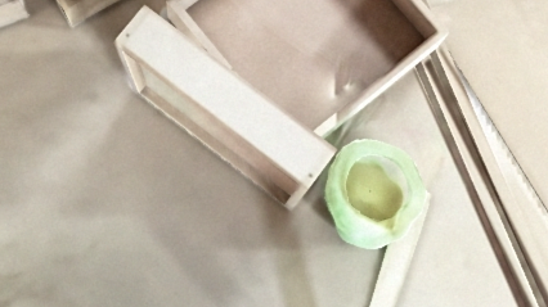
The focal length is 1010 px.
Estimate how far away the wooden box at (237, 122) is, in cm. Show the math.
Actual span ≈ 20.1 cm
Edges: (119, 33), (314, 180)
Span in pixels = √((314 − 119)² + (180 − 33)²) = 244 px
Distance from the camera = focal length × actual span / span in pixels = 1010 × 20.1 / 244 = 83.2 cm
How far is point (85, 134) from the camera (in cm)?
102.0
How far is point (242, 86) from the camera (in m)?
0.829
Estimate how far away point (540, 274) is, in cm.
99.7
